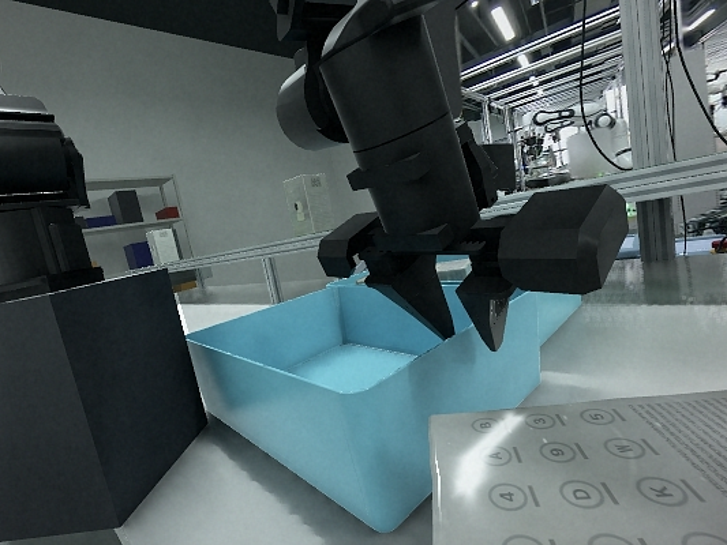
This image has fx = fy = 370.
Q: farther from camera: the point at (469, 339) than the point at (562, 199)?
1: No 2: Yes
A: 2: Yes
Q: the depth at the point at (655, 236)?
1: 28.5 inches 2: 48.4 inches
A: 1: 28.5 inches
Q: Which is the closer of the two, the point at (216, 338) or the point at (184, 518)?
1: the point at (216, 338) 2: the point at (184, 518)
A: 2: the point at (184, 518)
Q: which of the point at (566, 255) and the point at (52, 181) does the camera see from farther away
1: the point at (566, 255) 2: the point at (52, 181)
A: 2: the point at (52, 181)
